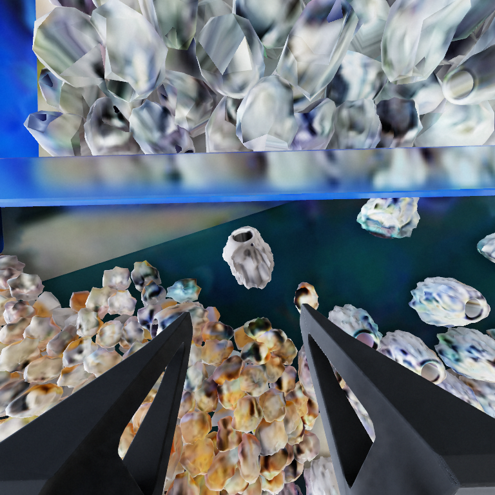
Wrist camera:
**Question:** in my own camera frame should I move up or down so I'm pointing straight at the spot at pixel (108, 25)
(1) up
(2) down
**Answer:** 1

**Question:** Looking at this frame, how far are the fingertips from the spot at pixel (269, 356)?
(1) 0.108 m
(2) 0.069 m
**Answer:** 2

**Question:** Is the gripper going to be short of the rough hollow ornament at (434, 293) even after moving 0.1 m in the direction it points?
(1) Yes
(2) No
**Answer:** 2

**Question:** What's the depth of the white hollow ornament at (249, 270) in this frame?
(1) 0.034 m
(2) 0.057 m
(3) 0.158 m
(4) 0.095 m
**Answer:** 3

**Question:** From what the wrist cam shows, up or down to be dead-on the spot at pixel (457, 187)?
(1) up
(2) down
**Answer:** 1

**Question:** The rough hollow ornament at (434, 293) — left of the gripper or not?
(1) Yes
(2) No
**Answer:** 2

**Question:** how far till the fingertips are even with the spot at pixel (108, 25)
(1) 0.057 m
(2) 0.035 m
(3) 0.094 m
**Answer:** 1

